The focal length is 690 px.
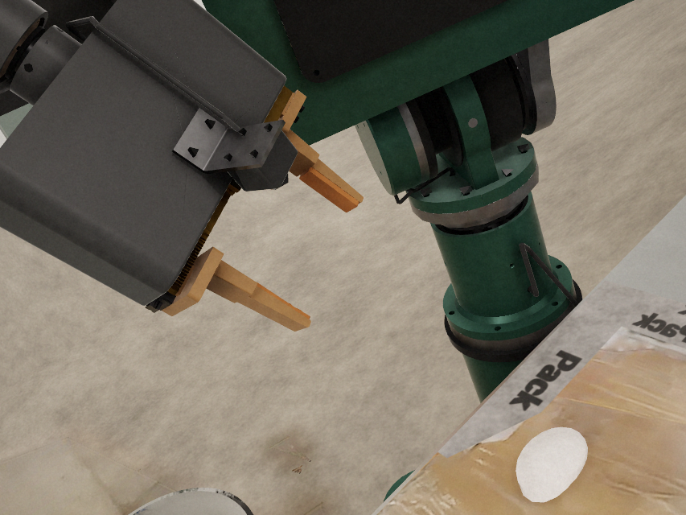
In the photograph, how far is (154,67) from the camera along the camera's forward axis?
12.32 inches

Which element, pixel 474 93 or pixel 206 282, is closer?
pixel 206 282

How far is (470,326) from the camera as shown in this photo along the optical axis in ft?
2.274

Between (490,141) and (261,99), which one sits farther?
(490,141)

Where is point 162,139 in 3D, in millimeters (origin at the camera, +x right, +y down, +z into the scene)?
(-82, -54, 312)

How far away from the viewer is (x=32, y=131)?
0.921 feet

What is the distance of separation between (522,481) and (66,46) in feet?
1.374

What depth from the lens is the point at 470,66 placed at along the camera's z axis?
1.626 ft

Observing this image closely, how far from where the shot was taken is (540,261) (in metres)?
0.646

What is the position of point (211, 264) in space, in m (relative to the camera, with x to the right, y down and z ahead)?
(-0.060, 0.003, 0.315)

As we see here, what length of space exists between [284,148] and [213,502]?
18.5 cm

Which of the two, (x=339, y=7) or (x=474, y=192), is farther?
(x=474, y=192)

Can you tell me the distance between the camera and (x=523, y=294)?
0.666 meters

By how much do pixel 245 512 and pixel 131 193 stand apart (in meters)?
0.161

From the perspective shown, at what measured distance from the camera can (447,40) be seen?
47.5cm

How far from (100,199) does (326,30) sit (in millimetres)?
212

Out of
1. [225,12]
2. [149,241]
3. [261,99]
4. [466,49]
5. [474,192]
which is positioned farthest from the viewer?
[474,192]

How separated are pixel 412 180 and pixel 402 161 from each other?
27 mm

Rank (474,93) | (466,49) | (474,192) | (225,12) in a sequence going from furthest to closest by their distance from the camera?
(474,192), (474,93), (466,49), (225,12)

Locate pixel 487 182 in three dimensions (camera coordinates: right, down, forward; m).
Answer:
(0.127, -0.066, 0.604)

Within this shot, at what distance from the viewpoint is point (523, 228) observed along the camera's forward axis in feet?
2.095

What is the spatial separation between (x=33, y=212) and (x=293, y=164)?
14.5 centimetres

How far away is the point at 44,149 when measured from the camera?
0.282 metres
